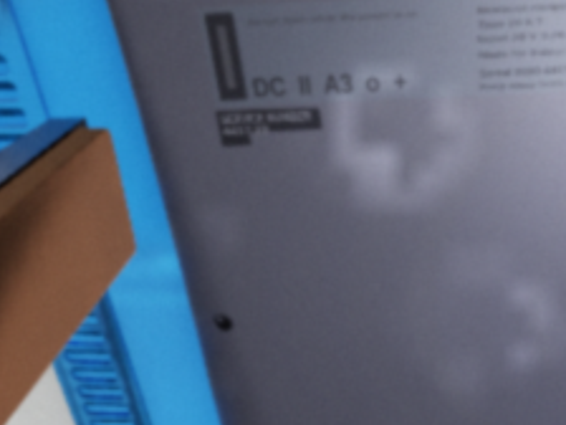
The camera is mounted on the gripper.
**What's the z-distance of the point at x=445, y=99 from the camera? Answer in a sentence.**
Its depth is about 19.8 centimeters.

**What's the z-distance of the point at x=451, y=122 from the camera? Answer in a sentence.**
Its depth is about 20.0 centimeters.

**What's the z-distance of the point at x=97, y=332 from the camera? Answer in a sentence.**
Its depth is about 28.1 centimeters.

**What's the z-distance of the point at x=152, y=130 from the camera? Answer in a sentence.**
Its depth is about 22.1 centimeters.

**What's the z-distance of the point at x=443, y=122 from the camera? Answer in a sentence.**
Its depth is about 20.1 centimeters.

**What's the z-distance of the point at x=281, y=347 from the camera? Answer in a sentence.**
Its depth is about 24.3 centimeters.

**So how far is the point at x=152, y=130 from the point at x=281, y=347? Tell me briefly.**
approx 7.7 centimeters

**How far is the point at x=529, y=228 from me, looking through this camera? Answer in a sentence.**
Its depth is about 20.8 centimeters.

